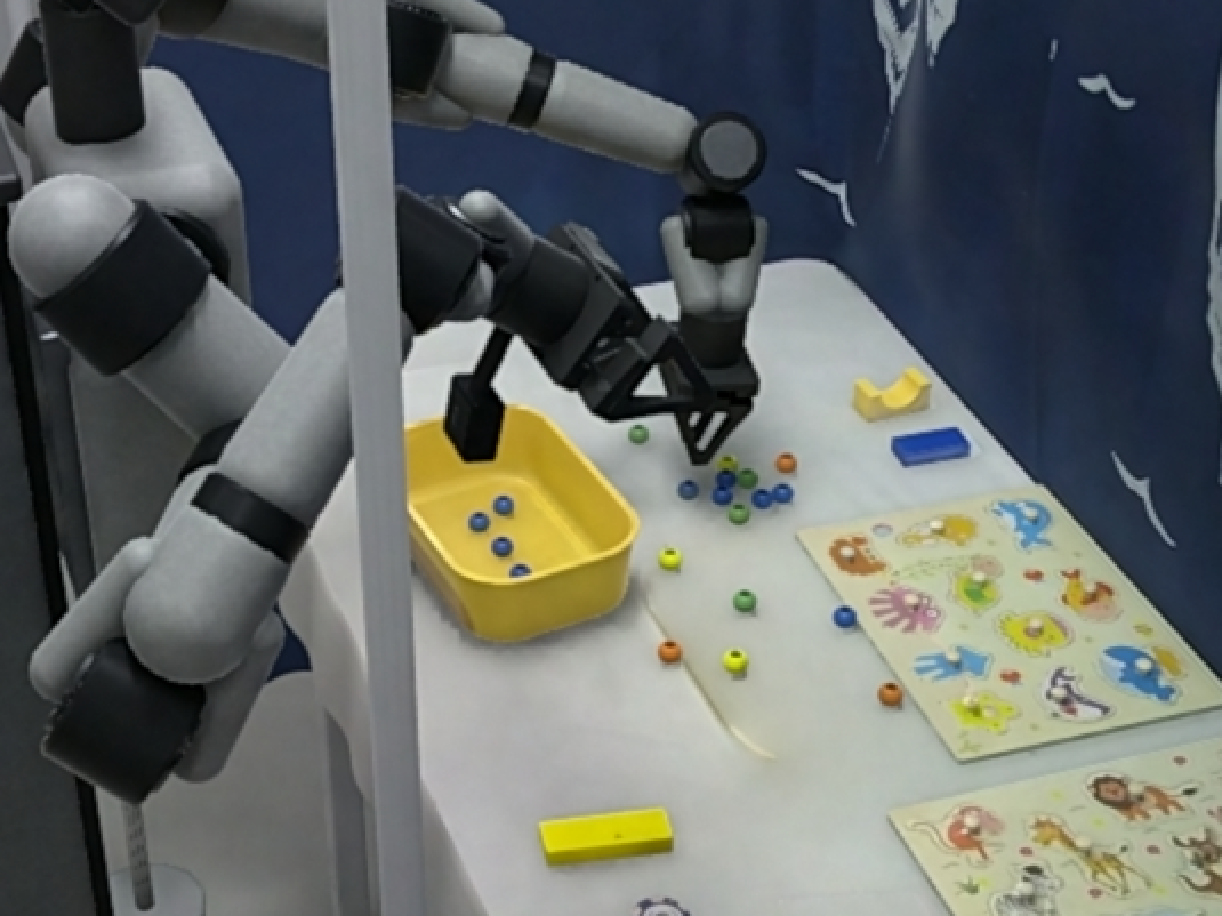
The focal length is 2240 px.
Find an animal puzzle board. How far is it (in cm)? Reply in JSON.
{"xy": [1156, 853], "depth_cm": 153.0}
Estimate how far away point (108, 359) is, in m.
1.336
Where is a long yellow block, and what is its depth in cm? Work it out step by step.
Location: (617, 837)
Opposite edges: (541, 845), (671, 829)
Span in the image = √((671 − 541)² + (845 − 829)²) = 131 px
Actual span ≈ 9.1 cm
Distance = focal length × actual span / span in the image = 2240 × 9.1 / 131 = 155.6 cm
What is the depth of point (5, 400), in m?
1.489
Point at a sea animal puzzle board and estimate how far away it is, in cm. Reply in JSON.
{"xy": [1006, 677], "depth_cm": 169.2}
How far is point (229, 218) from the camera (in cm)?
141.3
